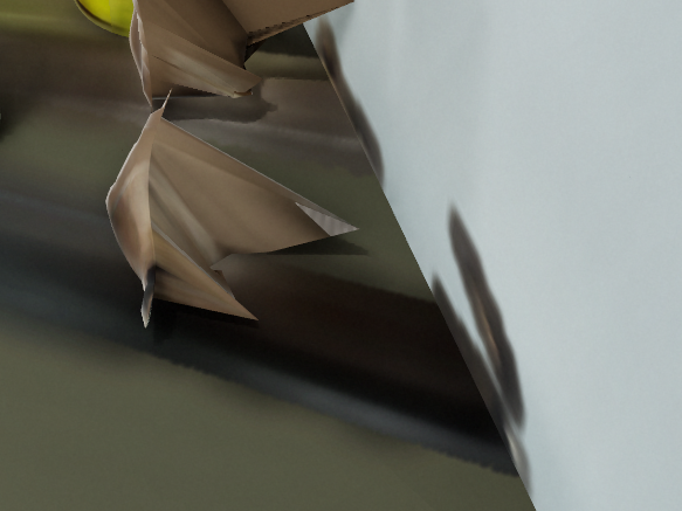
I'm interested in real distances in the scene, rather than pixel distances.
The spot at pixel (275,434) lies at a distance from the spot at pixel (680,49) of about 31.7 cm.
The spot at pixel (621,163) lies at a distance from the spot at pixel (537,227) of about 9.9 cm.
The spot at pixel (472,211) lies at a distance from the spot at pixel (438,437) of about 9.9 cm.
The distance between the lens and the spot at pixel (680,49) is 72.6 cm.
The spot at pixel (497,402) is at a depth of 97.5 cm.
